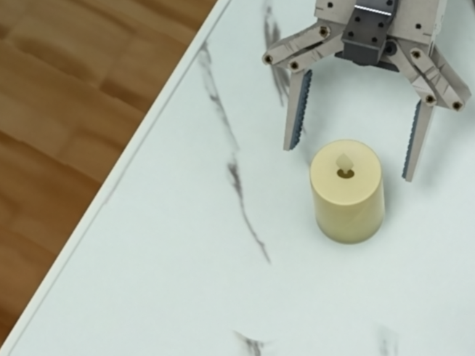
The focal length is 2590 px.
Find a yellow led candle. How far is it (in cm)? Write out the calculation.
Location: (338, 215)
Opposite edges: (312, 194), (383, 189)
Span in pixels = √((383 − 312)² + (194 − 189)²) = 71 px
Actual span ≈ 4.9 cm
Depth = focal length × actual span ÷ span in pixels = 2590 × 4.9 ÷ 71 = 178.7 cm
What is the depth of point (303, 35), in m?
1.742
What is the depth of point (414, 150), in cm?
174.7
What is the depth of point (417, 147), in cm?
174.6
